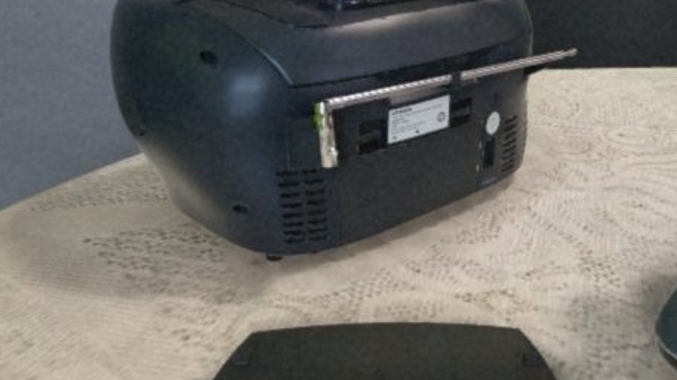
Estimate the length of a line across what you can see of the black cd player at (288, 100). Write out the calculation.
Real size ≈ 25.4 cm
Edges: (136, 144), (533, 32)
Size in pixels = √((533 − 136)² + (144 − 32)²) = 412 px
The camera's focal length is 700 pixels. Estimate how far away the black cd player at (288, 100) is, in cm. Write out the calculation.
Depth = focal length × real size / size in pixels = 700 × 25.4 / 412 = 43.2 cm
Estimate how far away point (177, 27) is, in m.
0.352
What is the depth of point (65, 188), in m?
0.495
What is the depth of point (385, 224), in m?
0.419
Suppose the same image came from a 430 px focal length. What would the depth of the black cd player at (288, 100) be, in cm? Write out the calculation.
Depth = focal length × real size / size in pixels = 430 × 25.4 / 412 = 26.5 cm
